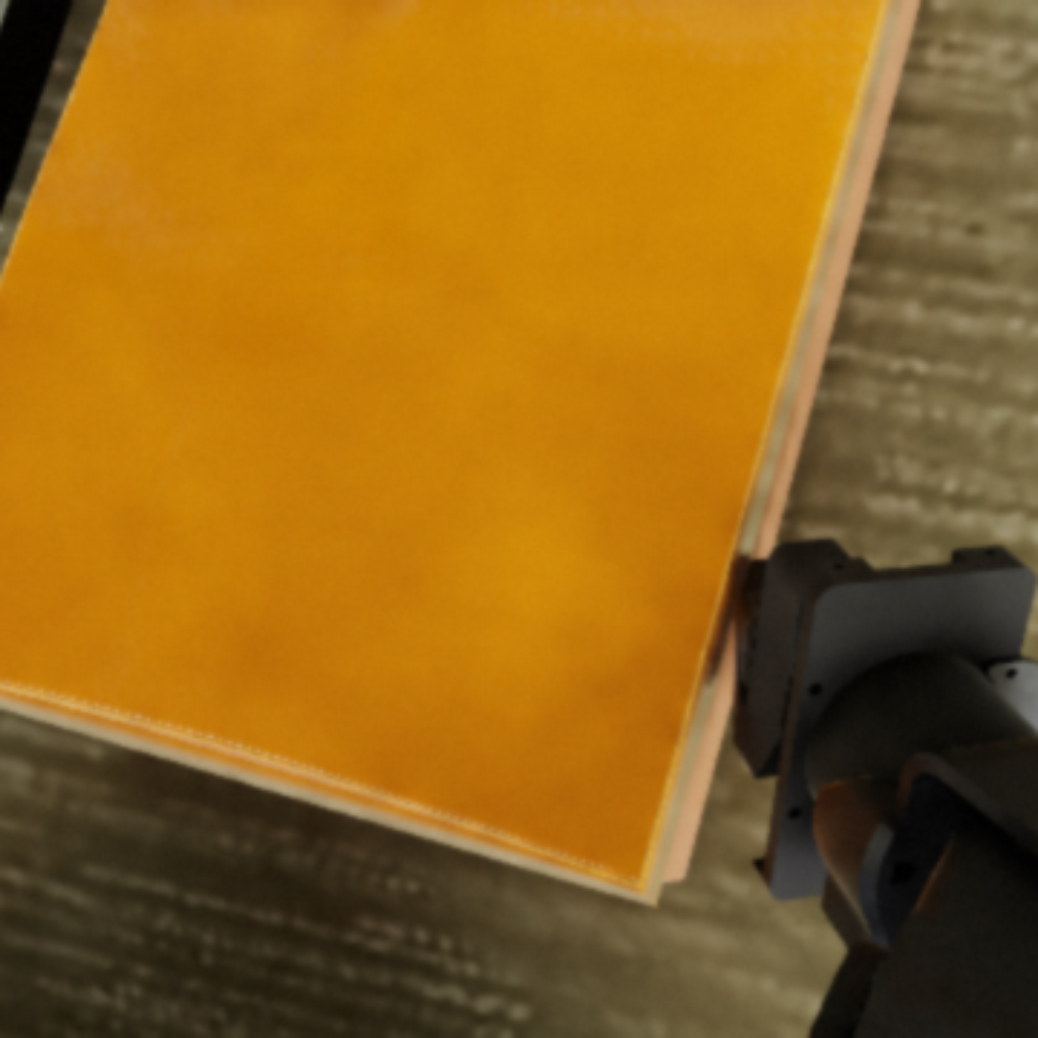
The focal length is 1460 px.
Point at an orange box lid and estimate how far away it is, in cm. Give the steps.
Pixel: (503, 260)
Opposite edges: (11, 244), (777, 453)
Span in pixels = √((777 − 11)² + (453 − 244)²) = 794 px
Real span ≈ 25.3 cm
Distance from the camera = focal length × real span ÷ span in pixels = 1460 × 25.3 ÷ 794 = 46.5 cm
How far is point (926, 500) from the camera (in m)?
0.574
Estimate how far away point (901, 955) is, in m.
0.281
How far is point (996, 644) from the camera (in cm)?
39.2
